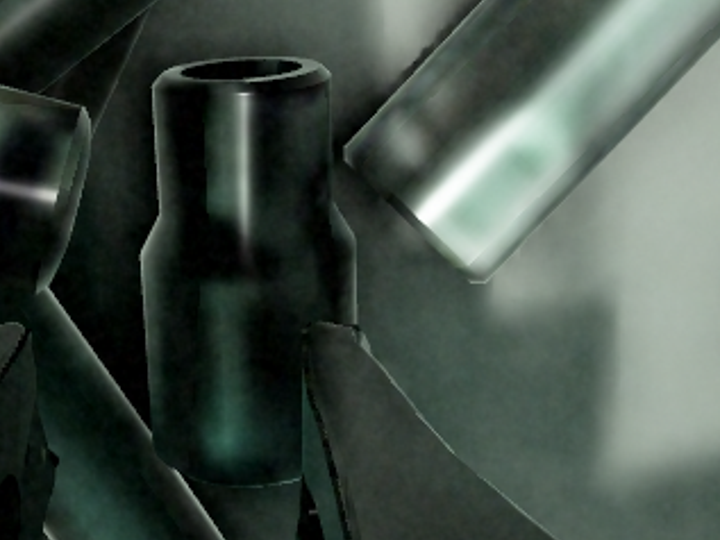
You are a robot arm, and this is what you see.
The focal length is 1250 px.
* **farther of the dark metal socket at (239, 298) and the spot at (225, 532):** spot at (225, 532)
* **point-to-point distance the dark metal socket at (239, 298)–the spot at (664, 1) (cm):** 4.9
* **depth separation the spot at (44, 48) to the silver tube at (553, 48) (cm):** 2.4
* **the spot at (282, 307) z distance from camera (cm):** 11.7
* **camera range to the spot at (126, 525) (cm):** 13.0
* **line length the spot at (225, 532) to the silver tube at (553, 48) (cm):** 6.9
* **the spot at (221, 459) z distance from camera (cm):** 12.1
